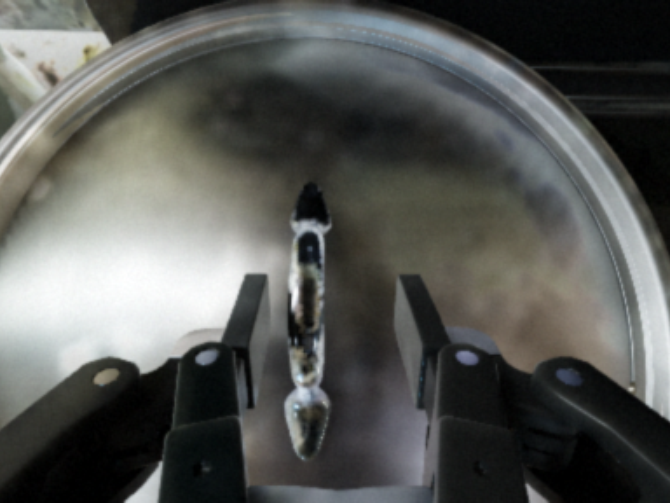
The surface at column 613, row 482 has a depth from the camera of eight centimetres.
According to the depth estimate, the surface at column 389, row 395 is fifteen centimetres from the camera.
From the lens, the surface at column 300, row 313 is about twelve centimetres away.
